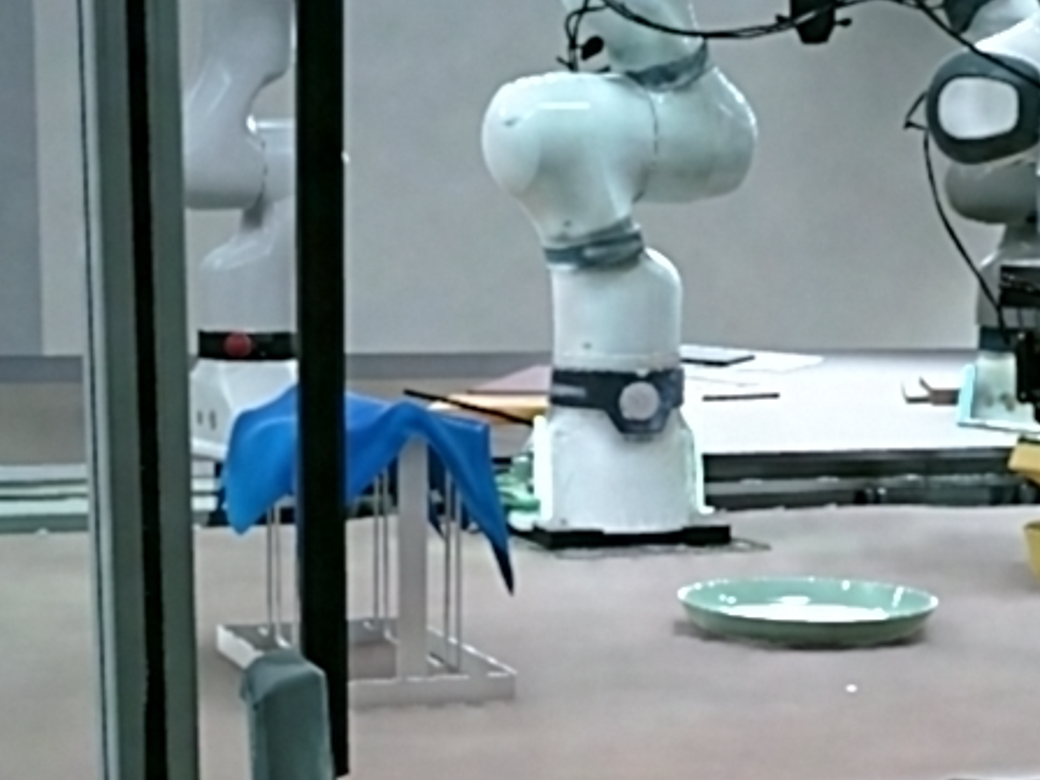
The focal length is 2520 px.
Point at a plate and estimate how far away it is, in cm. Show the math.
Position in the image: (862, 609)
Edge pixels: (687, 611), (933, 611)
Apparent size = 933 - 687 = 246 px
True size ≈ 17.2 cm
Distance from the camera = focal length · true size / apparent size = 2520 · 17.2 / 246 = 176.2 cm
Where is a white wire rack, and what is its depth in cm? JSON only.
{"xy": [477, 683], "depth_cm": 153.1}
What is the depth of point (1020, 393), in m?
2.05
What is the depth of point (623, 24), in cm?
213.4
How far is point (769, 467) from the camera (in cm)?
315.0
